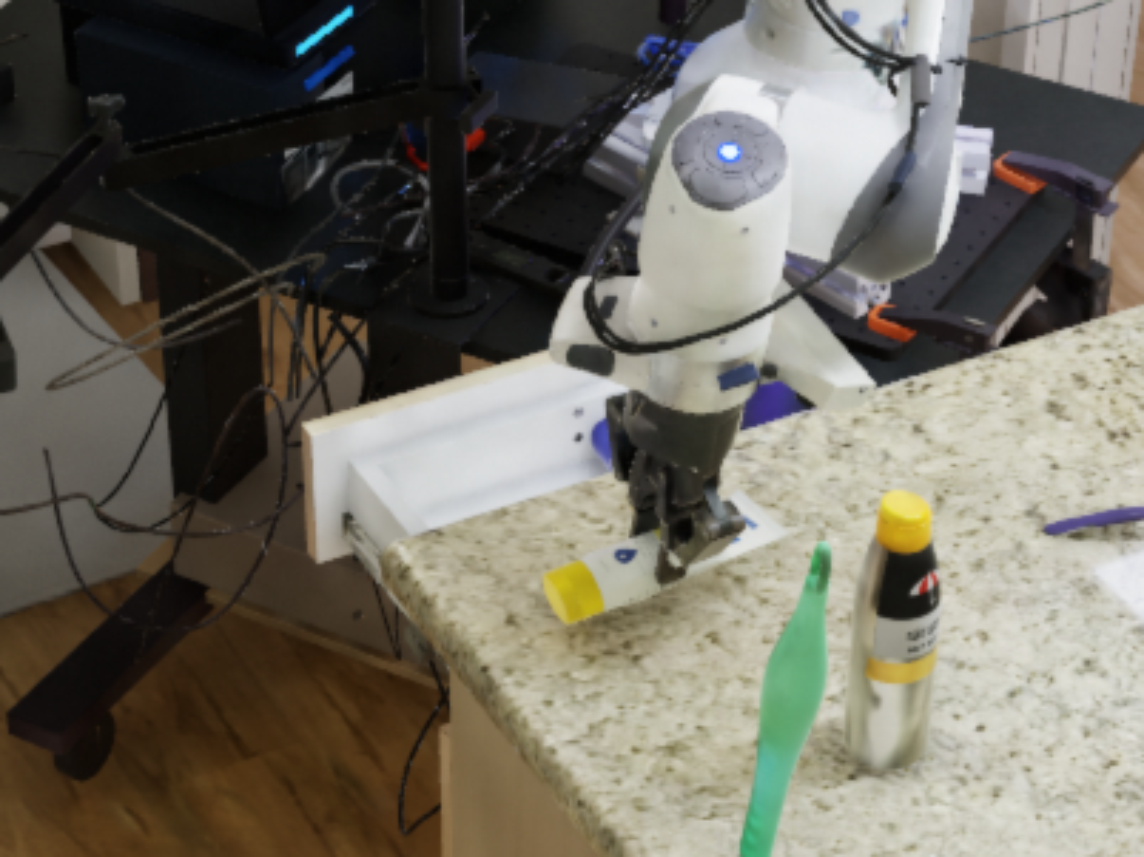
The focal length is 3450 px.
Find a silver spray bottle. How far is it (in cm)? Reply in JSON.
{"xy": [880, 710], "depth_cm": 213.6}
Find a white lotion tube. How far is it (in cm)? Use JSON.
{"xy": [618, 573], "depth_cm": 225.8}
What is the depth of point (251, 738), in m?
3.464
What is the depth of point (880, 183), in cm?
206.9
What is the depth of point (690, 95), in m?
2.112
